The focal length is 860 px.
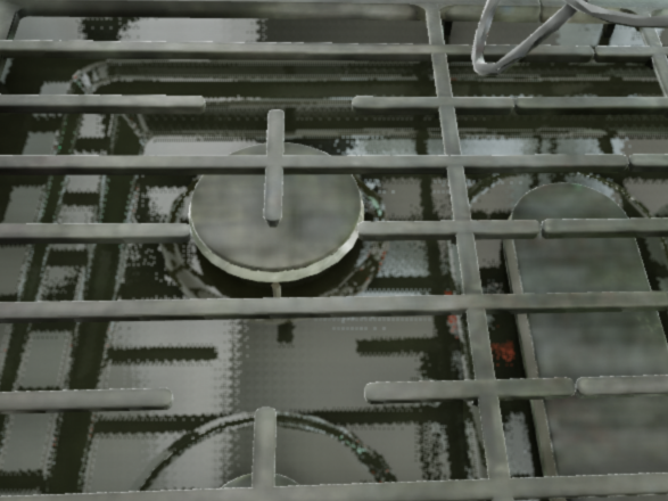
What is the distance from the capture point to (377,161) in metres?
0.495

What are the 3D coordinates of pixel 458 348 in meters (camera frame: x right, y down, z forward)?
(0.071, 0.057, 0.485)

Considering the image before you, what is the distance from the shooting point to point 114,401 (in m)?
0.397

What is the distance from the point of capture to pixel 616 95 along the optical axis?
59.7cm

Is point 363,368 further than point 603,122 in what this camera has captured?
No

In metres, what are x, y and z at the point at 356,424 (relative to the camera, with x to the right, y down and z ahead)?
(0.012, 0.093, 0.456)

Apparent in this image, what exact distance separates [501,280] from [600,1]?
0.751ft

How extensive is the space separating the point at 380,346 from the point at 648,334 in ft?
0.489

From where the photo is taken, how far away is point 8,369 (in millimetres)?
453

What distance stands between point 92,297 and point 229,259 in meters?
0.079

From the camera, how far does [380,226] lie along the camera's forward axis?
1.521 feet

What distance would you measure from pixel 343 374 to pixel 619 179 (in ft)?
0.792

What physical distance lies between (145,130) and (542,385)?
0.333m

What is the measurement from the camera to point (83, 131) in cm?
57.5

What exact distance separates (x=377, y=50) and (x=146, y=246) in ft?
0.630

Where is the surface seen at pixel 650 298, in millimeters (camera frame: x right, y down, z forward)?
(164, 25, 431)

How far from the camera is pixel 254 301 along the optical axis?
432 mm

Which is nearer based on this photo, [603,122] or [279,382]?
[279,382]

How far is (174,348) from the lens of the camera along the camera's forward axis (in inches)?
19.23

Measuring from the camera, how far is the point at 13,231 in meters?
0.462
